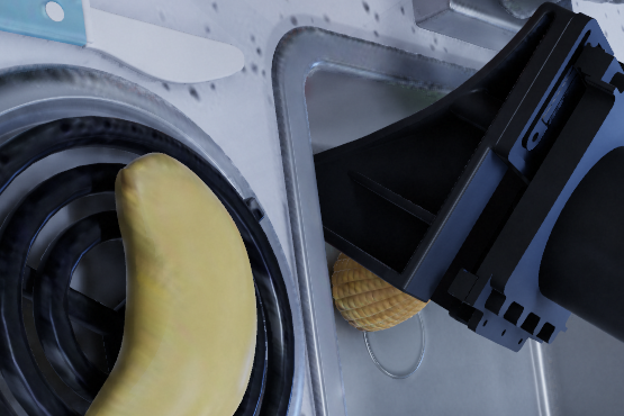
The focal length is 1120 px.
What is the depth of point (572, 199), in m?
0.349
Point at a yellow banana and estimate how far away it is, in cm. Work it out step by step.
Position in the image: (188, 367)
Endpoints: (124, 314), (256, 335)
Size in pixels = √((256 − 124)² + (335 − 314)²) = 134 px
Actual size ≈ 2.9 cm
Depth = focal length × actual size / size in pixels = 1120 × 2.9 / 134 = 24.2 cm
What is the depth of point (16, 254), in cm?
24.5
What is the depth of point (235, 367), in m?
0.250
